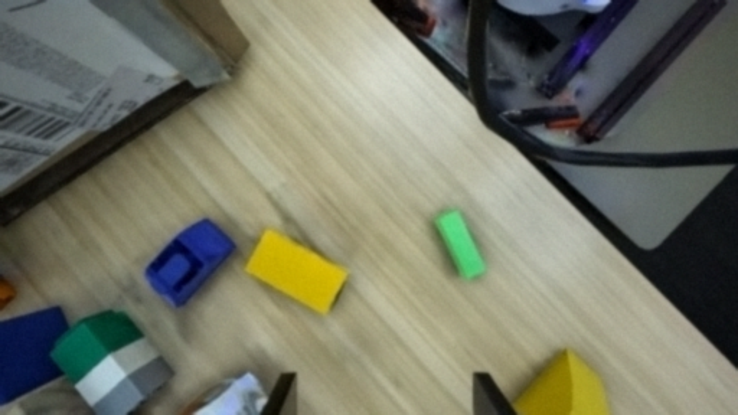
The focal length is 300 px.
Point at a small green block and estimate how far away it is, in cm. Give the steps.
Location: (459, 252)
Endpoints: (444, 211), (475, 276)
Apparent span = sqrt((475 - 444)**2 + (276 - 211)**2) = 72 px
Real span ~ 5.0 cm
Depth = focal length * real span / apparent span = 300 * 5.0 / 72 = 20.8 cm
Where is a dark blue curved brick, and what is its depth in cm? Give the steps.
Location: (190, 245)
Endpoints: (169, 243), (207, 278)
Apparent span = sqrt((207 - 169)**2 + (278 - 243)**2) = 52 px
Real span ~ 3.6 cm
Depth = focal length * real span / apparent span = 300 * 3.6 / 52 = 20.8 cm
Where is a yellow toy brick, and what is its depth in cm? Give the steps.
Location: (294, 260)
Endpoints: (256, 249), (337, 293)
Apparent span = sqrt((337 - 256)**2 + (293 - 249)**2) = 92 px
Real span ~ 6.3 cm
Depth = focal length * real span / apparent span = 300 * 6.3 / 92 = 20.5 cm
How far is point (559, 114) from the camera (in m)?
0.337
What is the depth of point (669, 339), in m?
0.220
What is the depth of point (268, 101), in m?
0.240
